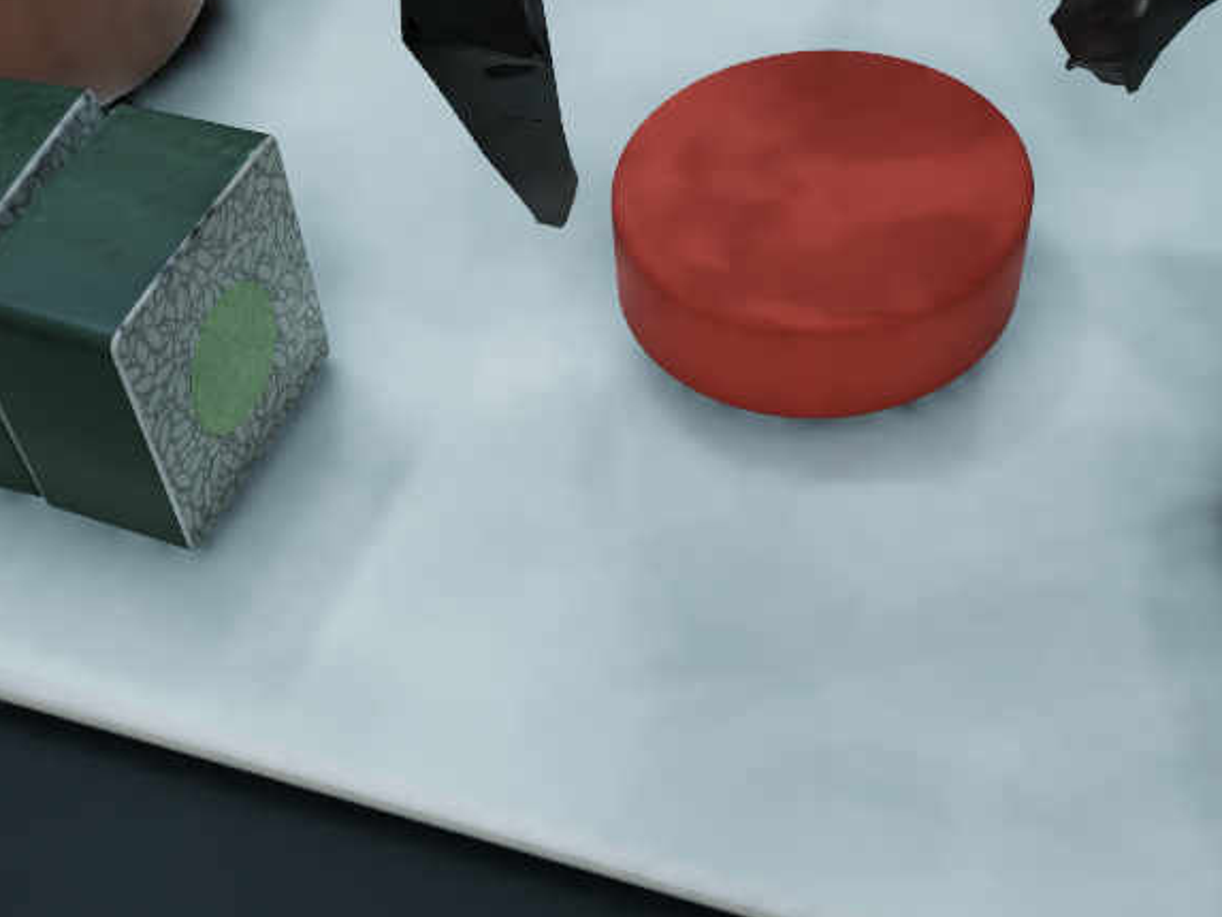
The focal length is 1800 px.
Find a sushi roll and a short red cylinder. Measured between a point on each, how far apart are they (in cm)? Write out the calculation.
Sushi roll: pixel (75, 308), depth ≈ 19.3 cm
Short red cylinder: pixel (847, 233), depth ≈ 21.1 cm
Offset in the image plane ≈ 8.8 cm
Depth offset = 21.1 − 19.3 = 1.8 cm
Straight-line distance = √(offset in the image plane² + depth offset²) = √(8.8² + 1.8²) = 9.0 cm
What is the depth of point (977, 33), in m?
0.257
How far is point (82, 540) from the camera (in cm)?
22.3
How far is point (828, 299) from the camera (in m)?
0.205
